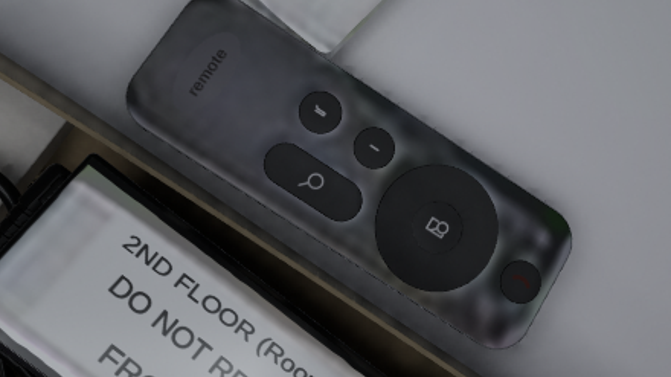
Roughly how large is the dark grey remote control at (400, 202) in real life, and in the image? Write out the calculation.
True span ≈ 14.1 cm
Edges: (158, 42), (545, 299)
Apparent span = √((545 − 158)² + (299 − 42)²) = 465 px
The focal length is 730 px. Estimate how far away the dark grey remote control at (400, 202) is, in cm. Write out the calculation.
Depth = focal length × true span ÷ apparent span = 730 × 14.1 ÷ 465 = 22.1 cm
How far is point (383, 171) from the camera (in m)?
0.224
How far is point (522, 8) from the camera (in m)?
0.248
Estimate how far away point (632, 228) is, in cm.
24.4
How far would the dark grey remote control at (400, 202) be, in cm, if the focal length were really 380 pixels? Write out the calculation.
Depth = focal length × true span ÷ apparent span = 380 × 14.1 ÷ 465 = 11.5 cm
